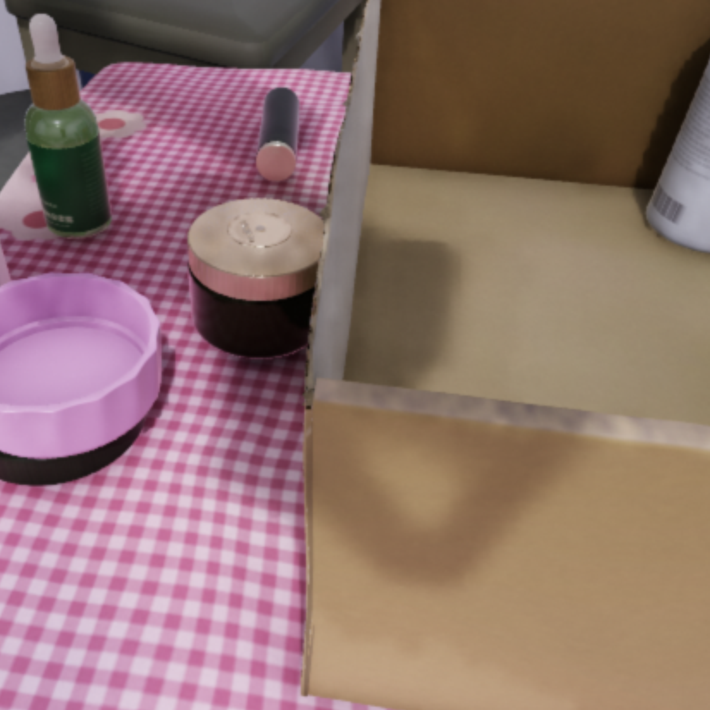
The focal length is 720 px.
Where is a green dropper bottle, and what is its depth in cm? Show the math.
Pixel: (64, 157)
Edges: (59, 110), (78, 238)
Apparent span = sqrt((78 - 59)^2 + (238 - 110)^2) = 129 px
Real span: about 5.8 cm
Depth = focal length * real span / apparent span = 720 * 5.8 / 129 = 32.4 cm
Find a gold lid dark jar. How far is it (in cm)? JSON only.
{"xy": [287, 317], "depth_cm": 26.3}
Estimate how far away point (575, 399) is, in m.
0.261
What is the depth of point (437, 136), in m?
0.375
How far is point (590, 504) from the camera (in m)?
0.118
